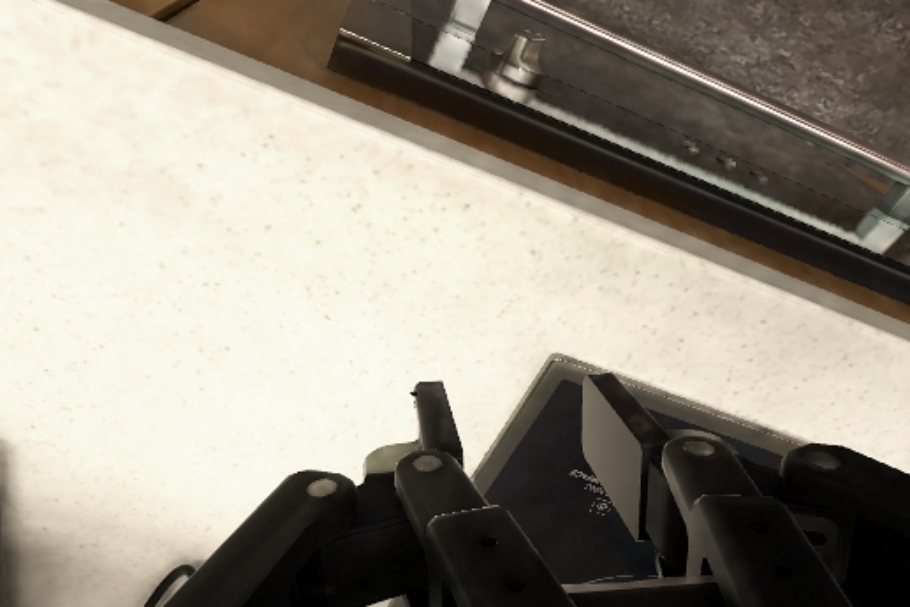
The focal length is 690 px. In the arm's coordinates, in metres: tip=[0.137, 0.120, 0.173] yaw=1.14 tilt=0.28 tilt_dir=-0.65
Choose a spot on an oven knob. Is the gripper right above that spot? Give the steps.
Oven knob: pixel (507, 64)
Spot straight below the gripper: (466, 189)
Gap right in the image ≈ 0.041 m
Gap up in the image ≈ 0.008 m
Image right, in the arm's axes = (cos(yaw), sin(yaw)) = (cos(1.14), sin(1.14)) = (0.418, 0.909)
Image up, in the arm's axes = (-sin(yaw), cos(yaw)) = (-0.909, 0.418)
Move = gap right · image right + gap up · image up = 0.041 · (0.418, 0.909) + 0.008 · (-0.909, 0.418) = (0.010, 0.041) m
Goal = tip + move = (0.137, 0.120) + (0.010, 0.041) = (0.147, 0.161) m
Length of the move = √(0.010² + 0.041²) = 0.042 m
Lined up (within 0.02 m)? 0.042 ≥ 0.02, so no
